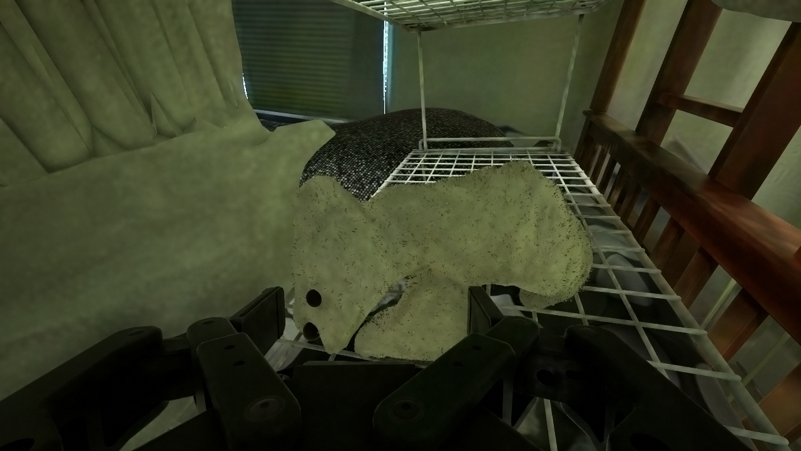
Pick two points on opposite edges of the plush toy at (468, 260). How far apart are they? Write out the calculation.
True span: about 16.0 cm
Endpoints: (292, 273), (592, 251)
Apparent span = sqrt((592 - 292)^2 + (273 - 251)^2) = 301 px
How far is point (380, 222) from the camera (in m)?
0.157
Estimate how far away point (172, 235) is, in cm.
12.0
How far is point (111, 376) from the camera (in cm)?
9.1
